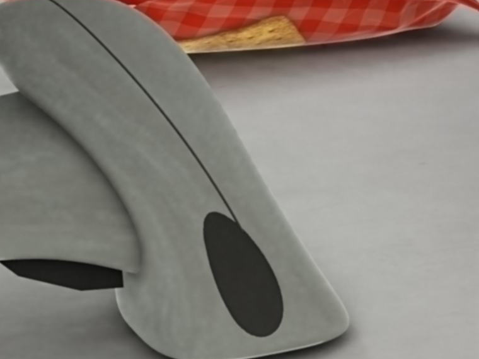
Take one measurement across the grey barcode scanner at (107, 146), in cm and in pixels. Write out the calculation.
Actual size ≈ 6.5 cm
Edge pixels: (79, 290), (135, 9)
Size in pixels = sqrt((135 - 79)^2 + (290 - 9)^2) = 287 px
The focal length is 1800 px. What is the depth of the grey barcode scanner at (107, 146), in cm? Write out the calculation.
Depth = focal length * actual size / size in pixels = 1800 * 6.5 / 287 = 40.8 cm
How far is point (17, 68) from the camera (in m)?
0.38
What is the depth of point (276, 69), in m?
0.68
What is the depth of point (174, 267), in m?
0.39
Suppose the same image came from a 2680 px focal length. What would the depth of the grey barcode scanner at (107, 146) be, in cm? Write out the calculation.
Depth = focal length * actual size / size in pixels = 2680 * 6.5 / 287 = 60.7 cm
